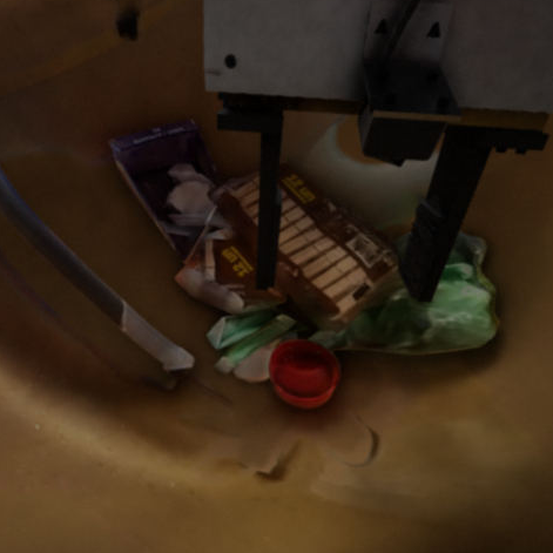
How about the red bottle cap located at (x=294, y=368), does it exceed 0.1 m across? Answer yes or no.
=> No.
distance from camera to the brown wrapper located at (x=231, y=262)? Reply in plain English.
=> In this image, the depth of the brown wrapper located at (x=231, y=262) is roughly 0.323 m.
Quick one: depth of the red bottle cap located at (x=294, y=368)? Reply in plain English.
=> The photo places the red bottle cap located at (x=294, y=368) at a depth of 0.286 m.
